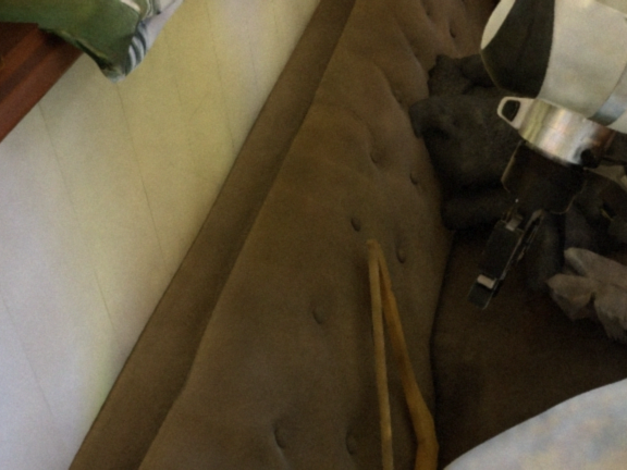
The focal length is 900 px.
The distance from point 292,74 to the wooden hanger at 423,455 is 0.59 m.
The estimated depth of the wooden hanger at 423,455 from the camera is 1.04 m.
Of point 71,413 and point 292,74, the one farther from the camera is point 292,74.
